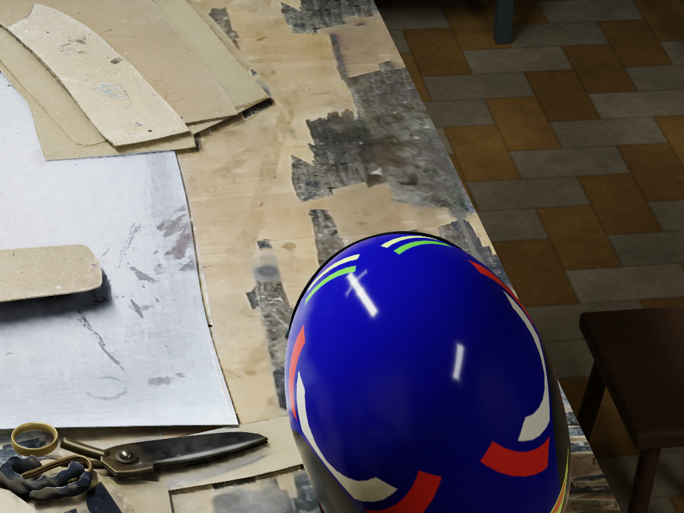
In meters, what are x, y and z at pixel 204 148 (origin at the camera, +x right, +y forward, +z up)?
(-0.166, 2.645, 0.129)

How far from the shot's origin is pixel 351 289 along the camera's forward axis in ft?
6.282

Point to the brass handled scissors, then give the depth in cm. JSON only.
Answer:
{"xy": [113, 459], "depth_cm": 209.0}

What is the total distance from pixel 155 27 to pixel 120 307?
630mm

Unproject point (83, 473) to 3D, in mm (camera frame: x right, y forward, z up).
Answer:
(-242, 2058, -203)

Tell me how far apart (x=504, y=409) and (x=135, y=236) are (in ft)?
2.268

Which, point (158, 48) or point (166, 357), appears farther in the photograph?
point (158, 48)

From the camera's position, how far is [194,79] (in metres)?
2.759

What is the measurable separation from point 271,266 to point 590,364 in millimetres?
1563

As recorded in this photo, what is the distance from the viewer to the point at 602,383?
3206mm

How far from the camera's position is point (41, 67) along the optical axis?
277.2cm

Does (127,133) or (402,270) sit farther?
(127,133)

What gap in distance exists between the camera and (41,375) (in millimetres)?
2226

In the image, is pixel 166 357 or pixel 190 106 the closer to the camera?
pixel 166 357

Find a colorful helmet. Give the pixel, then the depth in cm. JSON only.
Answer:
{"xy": [437, 408], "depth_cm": 187.7}

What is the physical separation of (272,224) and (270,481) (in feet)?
1.544

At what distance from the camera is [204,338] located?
229.6cm

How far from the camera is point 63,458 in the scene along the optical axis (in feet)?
6.822

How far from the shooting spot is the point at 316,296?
1948 mm
